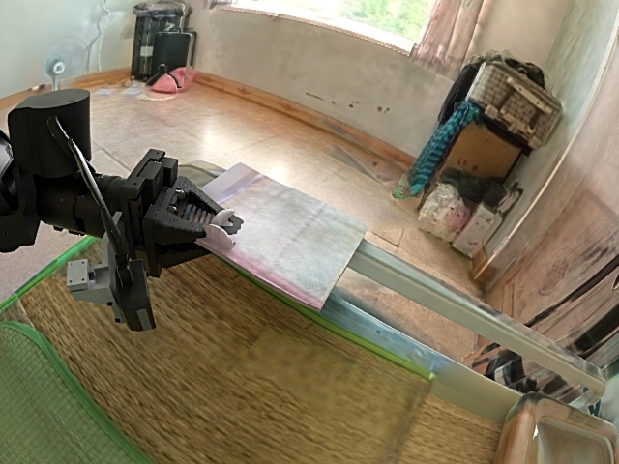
Tell me which of pixel 302,246 and pixel 129,206 sits nearer to the lens. Tell me briefly.
Answer:
The closer one is pixel 129,206.
From the white folded cloth at pixel 276,241, how far is pixel 18,172? Tell me briefly.
Answer:
The distance is about 23.3 cm.
Pixel 280,210 and pixel 130,189: which one is nearer to the camera? Tell me briefly.
Answer:
Pixel 130,189 is in front.
What's the z-distance of the white folded cloth at pixel 276,241 from the camera? Tell me briefly.
Answer:
The camera is 23.5 cm from the white folded cloth at pixel 276,241.
